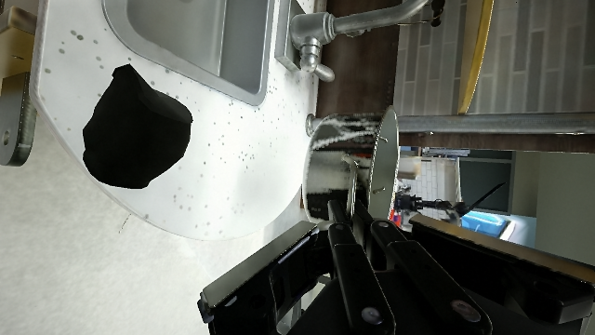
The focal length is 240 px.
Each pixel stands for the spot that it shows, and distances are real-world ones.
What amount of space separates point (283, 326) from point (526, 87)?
5.037 feet

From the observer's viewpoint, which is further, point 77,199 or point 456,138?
point 77,199

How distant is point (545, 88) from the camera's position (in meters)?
0.305

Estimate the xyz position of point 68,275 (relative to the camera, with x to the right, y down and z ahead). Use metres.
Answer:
(-0.576, 0.272, 0.598)

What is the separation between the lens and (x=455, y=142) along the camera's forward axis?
36.6 cm

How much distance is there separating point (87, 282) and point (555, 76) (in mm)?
1037

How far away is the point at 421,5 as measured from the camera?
0.276 m

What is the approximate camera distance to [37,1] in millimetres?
149

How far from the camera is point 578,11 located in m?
0.295

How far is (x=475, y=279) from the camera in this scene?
100 millimetres

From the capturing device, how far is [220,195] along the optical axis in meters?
0.266

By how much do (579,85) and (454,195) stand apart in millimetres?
1746

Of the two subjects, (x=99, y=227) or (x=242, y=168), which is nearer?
(x=242, y=168)

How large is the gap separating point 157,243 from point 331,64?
0.779 metres

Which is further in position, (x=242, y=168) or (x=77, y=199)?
(x=77, y=199)

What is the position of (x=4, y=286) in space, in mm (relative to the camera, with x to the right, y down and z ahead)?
(-623, 252, 505)

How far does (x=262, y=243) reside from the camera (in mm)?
1356
